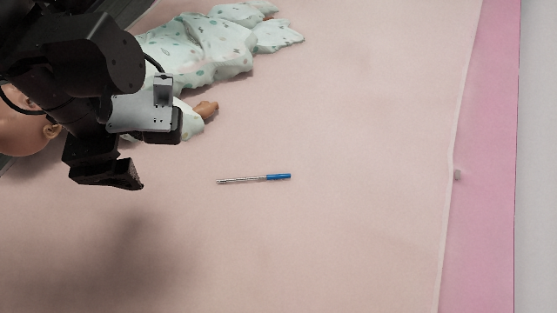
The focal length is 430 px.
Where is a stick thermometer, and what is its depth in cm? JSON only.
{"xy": [236, 179], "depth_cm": 71.1}
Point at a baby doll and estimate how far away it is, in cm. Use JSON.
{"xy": [226, 41], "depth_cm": 82.9}
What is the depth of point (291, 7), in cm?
98.1
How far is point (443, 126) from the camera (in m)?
0.817
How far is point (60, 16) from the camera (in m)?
0.380
